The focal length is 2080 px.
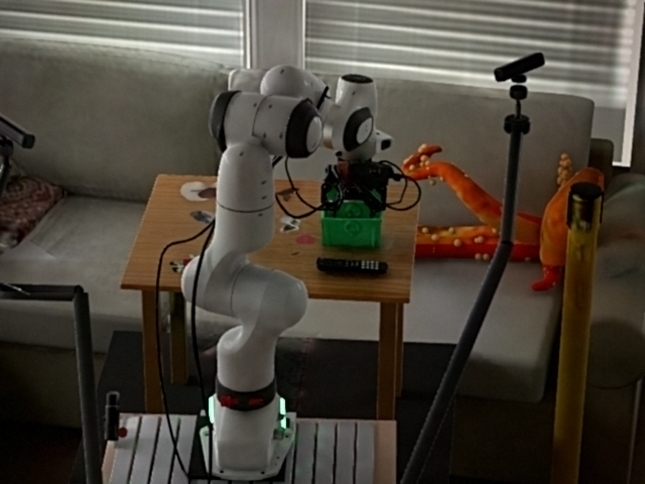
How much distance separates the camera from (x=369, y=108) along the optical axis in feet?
14.131

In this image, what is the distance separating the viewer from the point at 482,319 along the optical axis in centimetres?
394.2

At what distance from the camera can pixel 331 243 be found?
14.705 ft

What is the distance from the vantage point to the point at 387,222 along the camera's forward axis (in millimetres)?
4586

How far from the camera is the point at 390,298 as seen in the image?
4306 millimetres

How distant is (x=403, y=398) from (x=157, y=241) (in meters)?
0.779

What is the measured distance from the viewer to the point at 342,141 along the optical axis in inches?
167.29

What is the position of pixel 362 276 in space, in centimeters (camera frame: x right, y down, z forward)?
(8.4, 7.3, 437.8)

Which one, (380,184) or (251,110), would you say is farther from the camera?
(380,184)

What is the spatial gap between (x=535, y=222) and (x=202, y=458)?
1.617 meters

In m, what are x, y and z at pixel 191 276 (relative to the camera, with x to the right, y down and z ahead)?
(-0.250, 0.067, 3.980)

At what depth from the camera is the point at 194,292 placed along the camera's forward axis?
3.934 m

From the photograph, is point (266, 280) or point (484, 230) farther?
point (484, 230)

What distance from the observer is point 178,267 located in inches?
173.38

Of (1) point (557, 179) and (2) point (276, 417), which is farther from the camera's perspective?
(1) point (557, 179)

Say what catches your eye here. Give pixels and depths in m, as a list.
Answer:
- black remote (331,265): 4.379 m
- orange octopus (452,244): 5.516 m

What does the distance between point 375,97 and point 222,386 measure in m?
0.715

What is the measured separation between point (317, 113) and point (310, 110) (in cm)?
2.2
